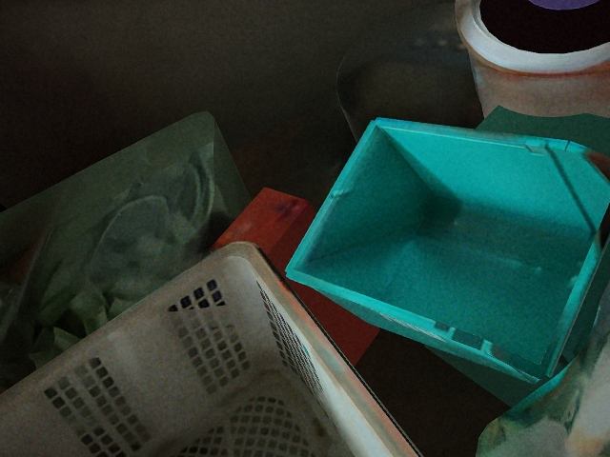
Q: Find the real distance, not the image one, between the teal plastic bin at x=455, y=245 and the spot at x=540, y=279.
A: My estimate is 9.0 centimetres.
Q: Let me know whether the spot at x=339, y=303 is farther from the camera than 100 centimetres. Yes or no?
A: No.
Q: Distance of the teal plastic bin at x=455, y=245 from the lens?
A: I'd estimate 65.9 centimetres.
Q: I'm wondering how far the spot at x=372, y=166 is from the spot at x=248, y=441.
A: It comes to 28.2 centimetres.
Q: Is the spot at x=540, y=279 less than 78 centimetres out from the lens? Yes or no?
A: Yes.
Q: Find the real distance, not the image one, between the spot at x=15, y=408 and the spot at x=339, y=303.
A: Just about 29.0 centimetres.
